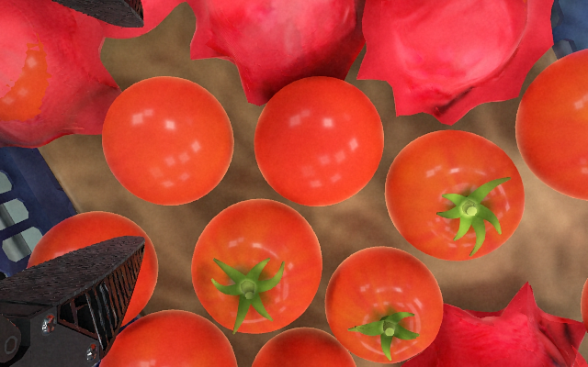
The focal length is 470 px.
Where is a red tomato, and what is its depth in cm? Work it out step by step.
Pixel: (173, 166)
Opposite edges: (102, 140), (234, 140)
Size in the image = 234 − 102 = 132 px
Actual size ≈ 5.9 cm
Distance = focal length × actual size / size in the image = 470 × 5.9 / 132 = 21.0 cm
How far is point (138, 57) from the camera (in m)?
0.252
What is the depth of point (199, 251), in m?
0.216
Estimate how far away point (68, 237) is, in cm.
21.9
